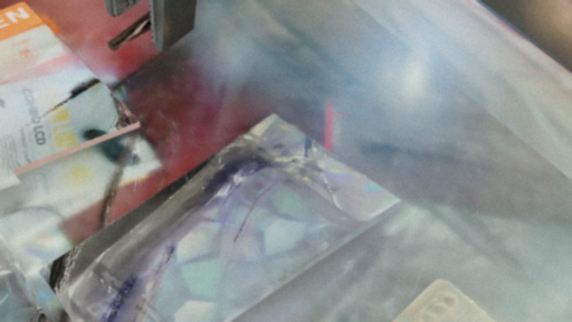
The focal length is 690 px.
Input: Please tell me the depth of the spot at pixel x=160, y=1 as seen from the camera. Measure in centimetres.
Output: Maybe 31.7 cm.
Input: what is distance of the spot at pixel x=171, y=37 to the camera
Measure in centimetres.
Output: Around 34.2 cm.
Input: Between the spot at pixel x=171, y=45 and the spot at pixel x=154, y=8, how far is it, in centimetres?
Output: About 2.8 cm.
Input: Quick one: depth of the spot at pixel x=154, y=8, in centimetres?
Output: About 32.3 cm from the camera.
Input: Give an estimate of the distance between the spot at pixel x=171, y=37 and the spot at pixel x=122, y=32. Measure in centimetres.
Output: Best guess: 2.5 cm.
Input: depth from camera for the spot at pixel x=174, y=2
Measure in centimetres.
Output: Close to 32.3 cm.
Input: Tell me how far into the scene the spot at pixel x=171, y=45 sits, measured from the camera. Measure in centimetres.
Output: Depth: 34.8 cm.
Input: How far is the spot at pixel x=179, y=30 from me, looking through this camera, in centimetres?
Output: I'd estimate 34.5 cm.
